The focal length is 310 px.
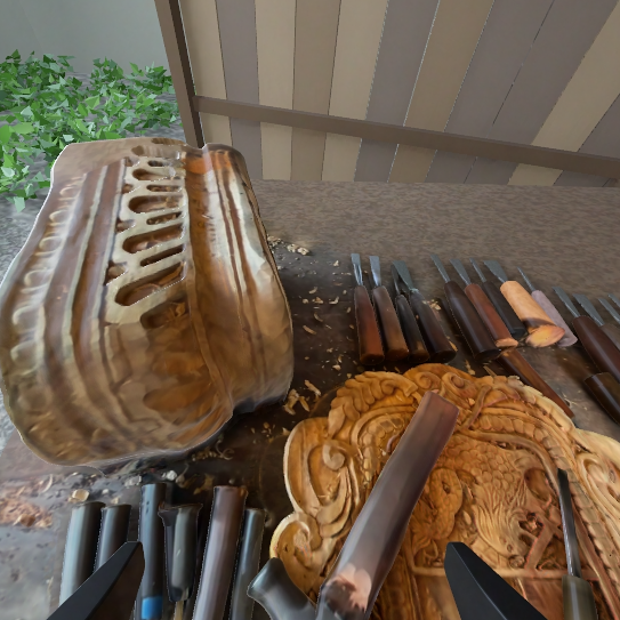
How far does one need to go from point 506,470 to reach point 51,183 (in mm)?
563

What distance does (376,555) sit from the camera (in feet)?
0.793

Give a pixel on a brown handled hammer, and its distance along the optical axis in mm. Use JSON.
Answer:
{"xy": [360, 564], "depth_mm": 237}

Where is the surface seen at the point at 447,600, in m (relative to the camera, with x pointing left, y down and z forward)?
(-0.108, 0.232, 0.249)

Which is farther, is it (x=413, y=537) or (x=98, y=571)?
(x=413, y=537)

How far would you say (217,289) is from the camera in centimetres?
25.6

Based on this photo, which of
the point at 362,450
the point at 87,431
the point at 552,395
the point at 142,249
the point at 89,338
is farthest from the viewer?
the point at 552,395

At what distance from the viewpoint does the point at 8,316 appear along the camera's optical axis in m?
0.209

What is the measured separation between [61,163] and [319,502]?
46.9cm

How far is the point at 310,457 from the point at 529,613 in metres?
0.264

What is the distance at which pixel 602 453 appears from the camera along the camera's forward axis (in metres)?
0.344

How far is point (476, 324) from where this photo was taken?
19.17 inches

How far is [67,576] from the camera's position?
0.260m

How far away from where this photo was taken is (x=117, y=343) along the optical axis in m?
0.206

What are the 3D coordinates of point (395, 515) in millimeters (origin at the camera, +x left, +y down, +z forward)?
(-71, 175, 263)

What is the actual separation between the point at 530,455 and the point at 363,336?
0.224 meters

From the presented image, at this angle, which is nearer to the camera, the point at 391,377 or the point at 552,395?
the point at 391,377

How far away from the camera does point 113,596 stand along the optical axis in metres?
0.067
